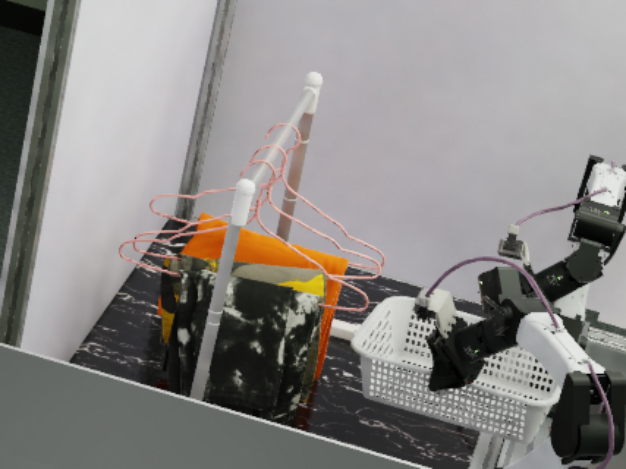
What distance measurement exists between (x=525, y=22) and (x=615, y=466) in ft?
2.732

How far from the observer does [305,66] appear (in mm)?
4608

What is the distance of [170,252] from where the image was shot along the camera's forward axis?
461.9 cm

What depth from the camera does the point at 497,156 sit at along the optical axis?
4587 mm

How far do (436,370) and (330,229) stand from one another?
831 millimetres

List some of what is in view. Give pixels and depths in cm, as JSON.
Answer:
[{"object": "white plastic basket", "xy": [383, 368], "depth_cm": 400.5}]

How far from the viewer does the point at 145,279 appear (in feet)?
14.773

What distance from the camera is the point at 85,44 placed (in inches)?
142.97

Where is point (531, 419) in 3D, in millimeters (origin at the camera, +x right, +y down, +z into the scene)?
(353, 300, 3960)

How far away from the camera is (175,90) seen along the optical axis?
4.432 metres

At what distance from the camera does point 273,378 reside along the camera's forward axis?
13.103 ft

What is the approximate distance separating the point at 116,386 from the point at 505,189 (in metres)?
2.319

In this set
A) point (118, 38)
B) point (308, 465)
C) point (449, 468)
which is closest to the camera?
point (308, 465)

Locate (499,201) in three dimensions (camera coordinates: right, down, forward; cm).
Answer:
(35.1, -6.2, 462.2)

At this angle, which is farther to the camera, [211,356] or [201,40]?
[201,40]

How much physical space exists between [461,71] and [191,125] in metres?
0.539

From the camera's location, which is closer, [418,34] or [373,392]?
[373,392]

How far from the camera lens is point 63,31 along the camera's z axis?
335.4 centimetres
